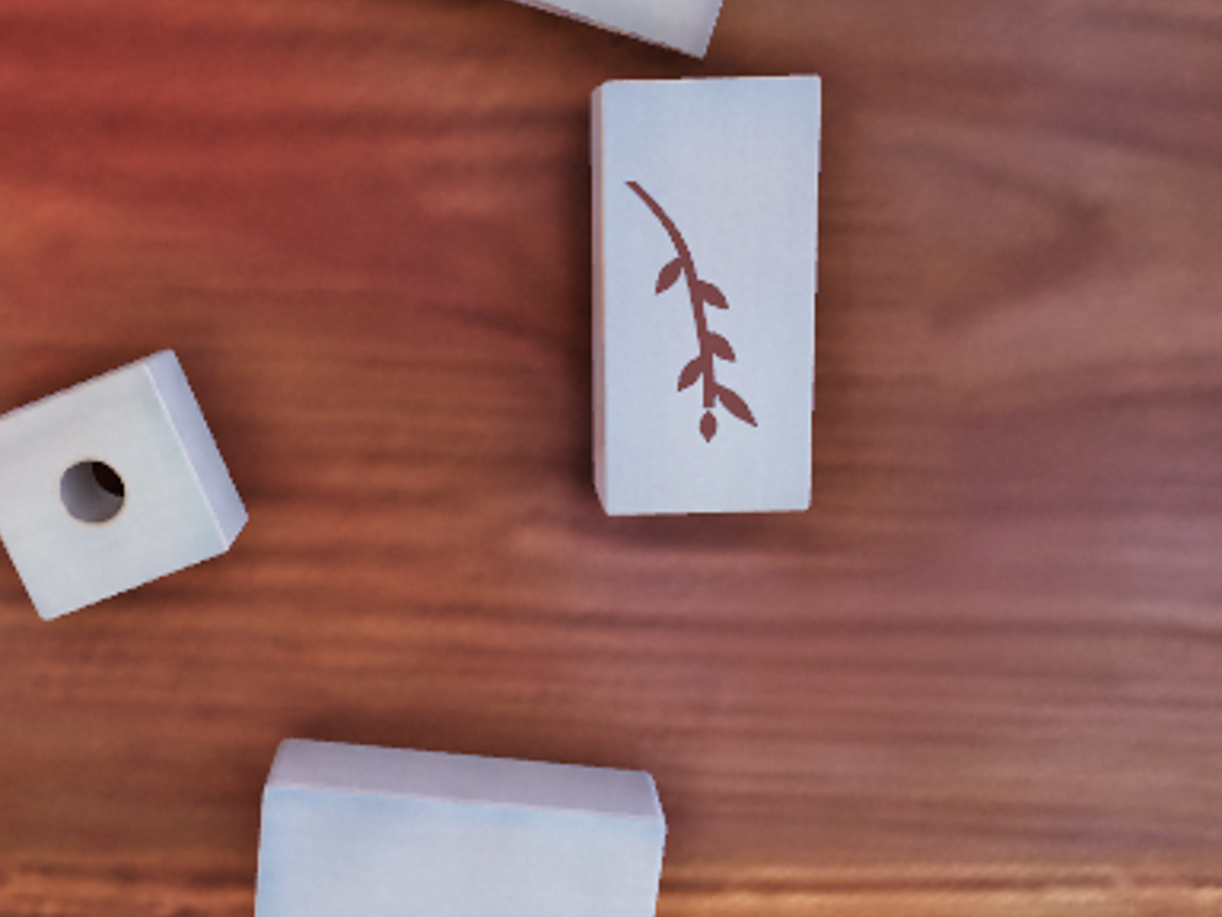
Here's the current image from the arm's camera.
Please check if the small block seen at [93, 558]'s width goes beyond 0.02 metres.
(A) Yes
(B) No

(A)

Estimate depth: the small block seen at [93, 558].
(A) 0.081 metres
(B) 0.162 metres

(B)

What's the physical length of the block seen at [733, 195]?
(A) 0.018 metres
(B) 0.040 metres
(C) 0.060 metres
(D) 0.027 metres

(C)

